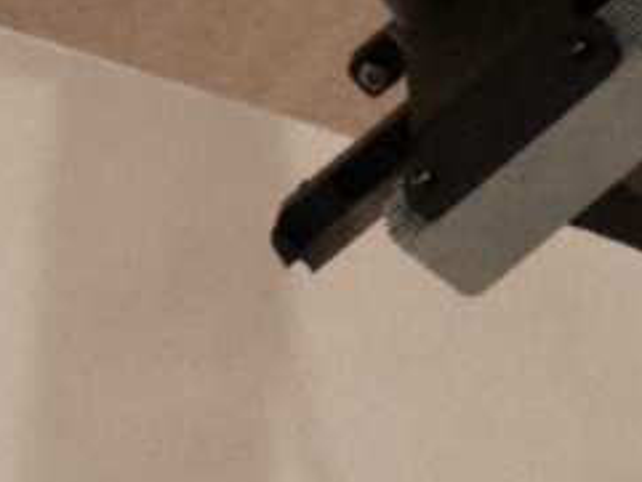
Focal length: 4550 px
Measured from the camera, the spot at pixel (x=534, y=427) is 1.31 m away.
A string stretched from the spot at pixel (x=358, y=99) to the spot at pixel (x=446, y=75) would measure 1.61 m.
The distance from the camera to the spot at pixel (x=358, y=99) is 2.61 m.
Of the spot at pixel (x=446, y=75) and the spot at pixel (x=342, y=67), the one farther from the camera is the spot at pixel (x=342, y=67).
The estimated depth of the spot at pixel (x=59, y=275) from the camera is 1.36 m.
